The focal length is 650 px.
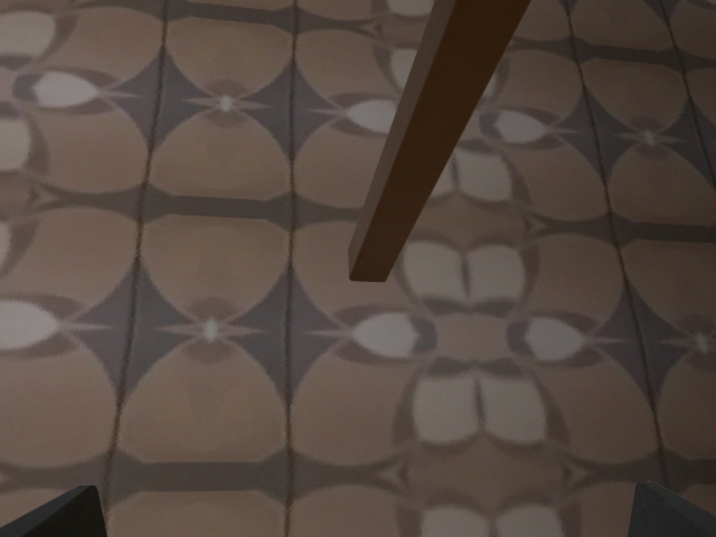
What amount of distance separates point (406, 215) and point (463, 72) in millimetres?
221

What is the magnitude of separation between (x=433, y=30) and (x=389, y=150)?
0.154 meters

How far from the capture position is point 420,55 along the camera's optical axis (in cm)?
52.0

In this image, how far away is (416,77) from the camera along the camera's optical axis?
1.732 ft

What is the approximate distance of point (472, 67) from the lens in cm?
48.4

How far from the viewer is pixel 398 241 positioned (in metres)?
0.742

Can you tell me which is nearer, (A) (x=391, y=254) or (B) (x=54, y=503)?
(B) (x=54, y=503)

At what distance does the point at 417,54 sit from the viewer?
1.731 ft

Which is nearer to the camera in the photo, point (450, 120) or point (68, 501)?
point (68, 501)

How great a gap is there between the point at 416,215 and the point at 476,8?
0.281 metres

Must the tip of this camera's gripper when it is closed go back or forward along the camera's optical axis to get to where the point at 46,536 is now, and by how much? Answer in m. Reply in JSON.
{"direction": "back", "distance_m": 0.018}

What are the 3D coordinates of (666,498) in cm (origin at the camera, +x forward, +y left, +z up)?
(9.8, -4.6, -3.4)

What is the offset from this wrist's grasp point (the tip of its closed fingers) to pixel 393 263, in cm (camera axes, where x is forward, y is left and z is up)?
(68.6, -4.2, 4.8)

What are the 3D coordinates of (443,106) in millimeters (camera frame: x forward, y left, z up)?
(525, -69, 130)

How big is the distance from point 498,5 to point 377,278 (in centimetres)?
45.1

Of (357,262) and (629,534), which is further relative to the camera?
(357,262)

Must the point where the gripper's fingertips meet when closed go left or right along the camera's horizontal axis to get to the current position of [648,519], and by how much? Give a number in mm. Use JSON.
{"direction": "right", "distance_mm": 44}

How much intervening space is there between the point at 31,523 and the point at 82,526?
0.013 meters

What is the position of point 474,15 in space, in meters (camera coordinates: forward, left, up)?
(0.437, -0.078, 0.170)

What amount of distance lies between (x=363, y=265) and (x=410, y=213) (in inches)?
5.43

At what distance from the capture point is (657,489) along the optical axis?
0.333 ft

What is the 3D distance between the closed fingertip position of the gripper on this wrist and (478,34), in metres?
0.407

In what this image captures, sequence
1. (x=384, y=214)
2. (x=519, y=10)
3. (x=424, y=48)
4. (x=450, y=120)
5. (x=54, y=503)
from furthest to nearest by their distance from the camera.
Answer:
1. (x=384, y=214)
2. (x=450, y=120)
3. (x=424, y=48)
4. (x=519, y=10)
5. (x=54, y=503)

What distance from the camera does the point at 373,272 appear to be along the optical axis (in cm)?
81.9

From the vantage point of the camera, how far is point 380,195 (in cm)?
65.6

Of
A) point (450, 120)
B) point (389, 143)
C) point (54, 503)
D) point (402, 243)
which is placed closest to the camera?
point (54, 503)

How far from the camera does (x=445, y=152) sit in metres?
0.584
